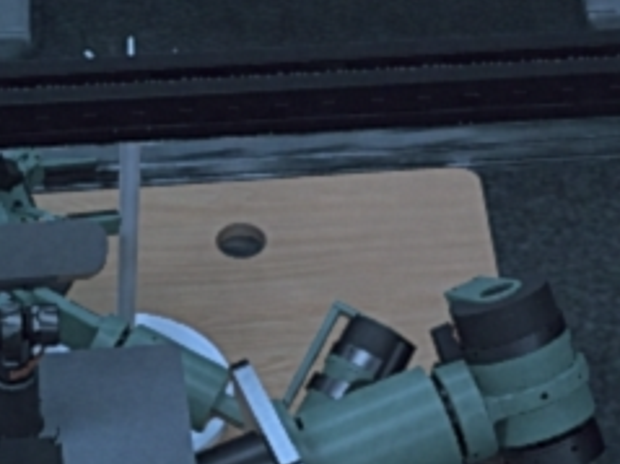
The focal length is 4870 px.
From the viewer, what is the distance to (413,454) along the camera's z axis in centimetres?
384.5

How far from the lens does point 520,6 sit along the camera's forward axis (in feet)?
19.712

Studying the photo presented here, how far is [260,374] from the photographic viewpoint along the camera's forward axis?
4.715 metres

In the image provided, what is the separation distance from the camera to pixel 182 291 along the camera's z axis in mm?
4793

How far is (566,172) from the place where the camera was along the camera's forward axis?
19.028 ft

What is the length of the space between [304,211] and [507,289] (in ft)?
3.285

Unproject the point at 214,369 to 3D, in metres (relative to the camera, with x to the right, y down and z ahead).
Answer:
(-0.084, 0.120, 4.246)

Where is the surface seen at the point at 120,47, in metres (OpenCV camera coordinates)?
(-0.231, -0.225, 5.943)

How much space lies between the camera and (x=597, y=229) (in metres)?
5.732

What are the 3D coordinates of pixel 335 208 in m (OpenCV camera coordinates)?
(0.026, -0.023, 4.879)

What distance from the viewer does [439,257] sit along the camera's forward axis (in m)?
4.832

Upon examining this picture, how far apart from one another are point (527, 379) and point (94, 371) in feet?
1.128

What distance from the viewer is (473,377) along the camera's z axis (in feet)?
12.829

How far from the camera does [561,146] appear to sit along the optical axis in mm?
5803

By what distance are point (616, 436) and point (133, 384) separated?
5.748ft

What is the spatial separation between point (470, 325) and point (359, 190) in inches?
41.29
